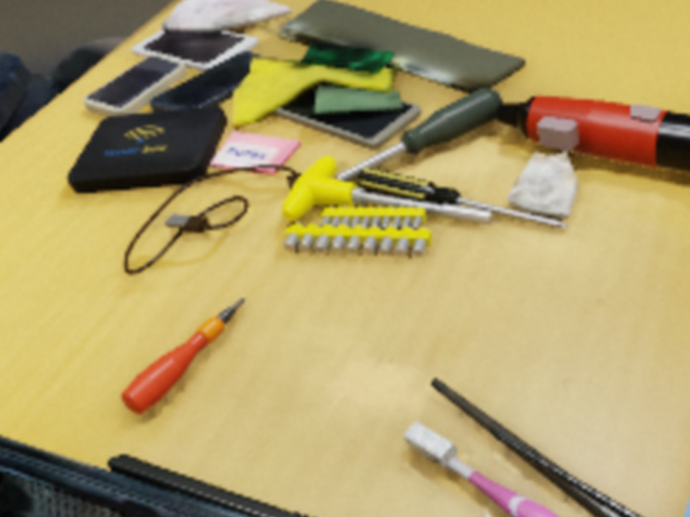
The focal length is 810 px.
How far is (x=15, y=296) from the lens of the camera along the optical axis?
26.01 inches

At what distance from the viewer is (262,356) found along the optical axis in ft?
1.807

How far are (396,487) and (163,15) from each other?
30.07 inches

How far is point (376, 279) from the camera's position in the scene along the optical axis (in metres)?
0.581

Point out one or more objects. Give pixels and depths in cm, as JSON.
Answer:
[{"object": "black box", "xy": [126, 149], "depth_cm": 76.2}, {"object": "white folded sheet", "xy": [220, 7], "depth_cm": 95.9}, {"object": "yellow duster", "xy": [265, 72], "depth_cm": 81.9}, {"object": "phone", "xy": [364, 126], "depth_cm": 71.9}]

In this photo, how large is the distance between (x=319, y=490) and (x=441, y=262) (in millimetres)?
190

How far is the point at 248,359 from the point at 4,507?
0.526ft

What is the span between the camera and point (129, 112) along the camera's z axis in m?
0.840

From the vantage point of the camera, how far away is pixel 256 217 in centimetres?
66.9

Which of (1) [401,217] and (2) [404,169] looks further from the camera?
(2) [404,169]

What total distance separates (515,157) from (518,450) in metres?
0.289

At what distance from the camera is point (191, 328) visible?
588 millimetres

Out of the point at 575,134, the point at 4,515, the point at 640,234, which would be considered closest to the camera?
the point at 4,515

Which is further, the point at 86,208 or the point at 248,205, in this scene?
the point at 86,208

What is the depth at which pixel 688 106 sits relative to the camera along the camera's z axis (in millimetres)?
651

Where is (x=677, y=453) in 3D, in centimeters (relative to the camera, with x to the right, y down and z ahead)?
(17.9, 10.5, 42.5)

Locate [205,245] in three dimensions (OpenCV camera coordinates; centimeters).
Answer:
(-10.8, -1.1, 65.5)

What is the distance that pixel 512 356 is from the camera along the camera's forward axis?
500 millimetres
